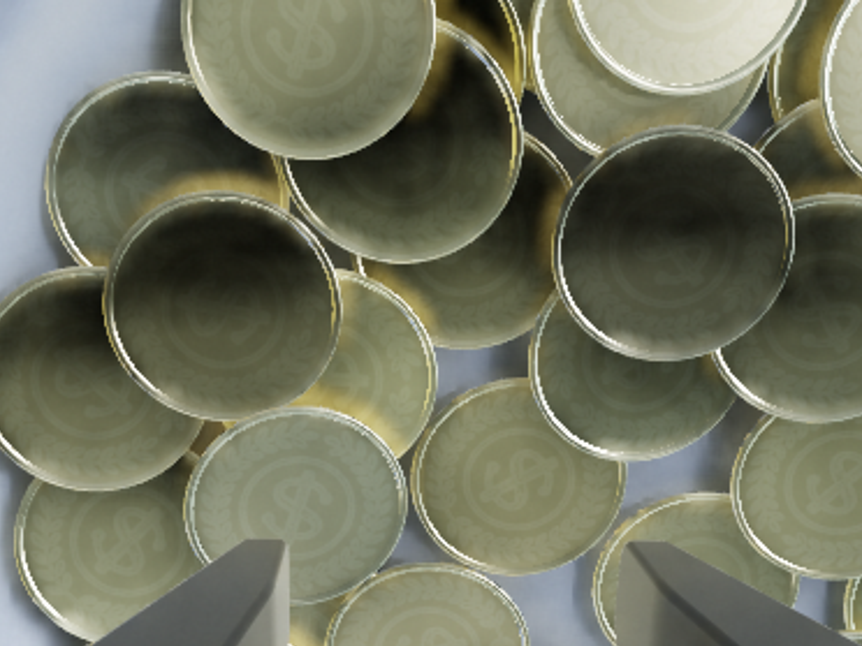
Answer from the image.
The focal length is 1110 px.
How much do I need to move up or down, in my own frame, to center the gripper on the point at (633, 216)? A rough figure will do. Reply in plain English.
To bring the jaws onto the point at (633, 216) vertically in the wrist view, the gripper should travel 1 inch up.
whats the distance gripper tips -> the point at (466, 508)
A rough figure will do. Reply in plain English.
The Euclidean distance from the gripper fingertips to the point at (466, 508) is 3 inches.
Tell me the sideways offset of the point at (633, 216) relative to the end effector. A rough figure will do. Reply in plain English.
The lateral move that lines the hand up with the point at (633, 216) is 1 inch right.
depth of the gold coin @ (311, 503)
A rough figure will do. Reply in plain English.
The camera sees the gold coin @ (311, 503) at a depth of 7 inches.
